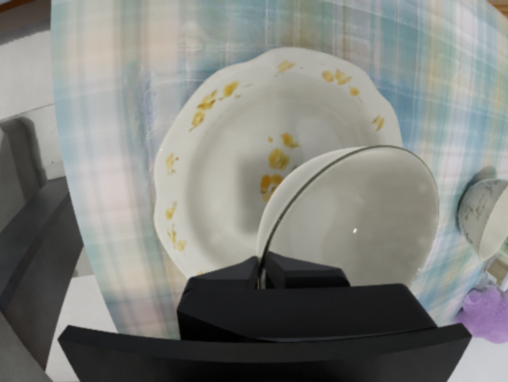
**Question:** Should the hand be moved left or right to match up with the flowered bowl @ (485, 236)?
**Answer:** right

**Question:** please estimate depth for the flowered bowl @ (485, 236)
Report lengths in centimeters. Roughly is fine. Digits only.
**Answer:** 35

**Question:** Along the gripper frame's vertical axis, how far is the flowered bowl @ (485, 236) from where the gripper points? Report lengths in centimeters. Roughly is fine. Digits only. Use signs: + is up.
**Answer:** -7

